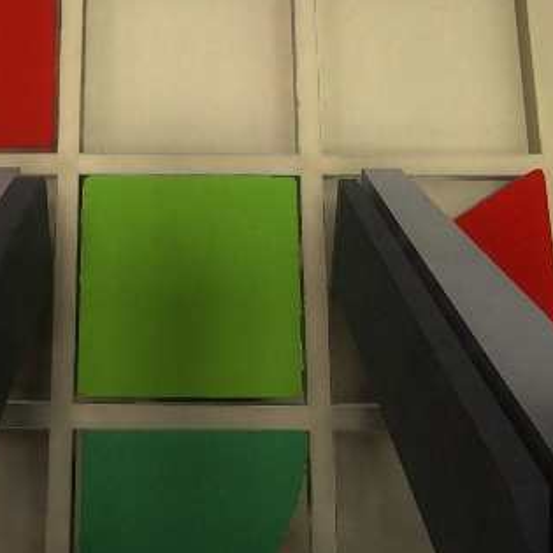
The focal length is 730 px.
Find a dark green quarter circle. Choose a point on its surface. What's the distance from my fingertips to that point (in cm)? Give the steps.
Where the fingertips would meet: pixel (190, 227), depth ≈ 8.0 cm
Dark green quarter circle: pixel (186, 534), depth ≈ 7.8 cm
Forward = object depth - fingertip depth = 7.8 - 8.0 = -0.2 cm
Right of the fingertips ≈ 0.0 cm
Down from the fingertips ≈ 3.3 cm
Distance = sqrt(forward^2 + right^2 + down^2) = sqrt((-0.2)^2 + 0.0^2 + 3.3^2) = 3.3 cm
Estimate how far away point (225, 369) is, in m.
0.082
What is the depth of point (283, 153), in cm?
9.1
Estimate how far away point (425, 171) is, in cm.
8.7
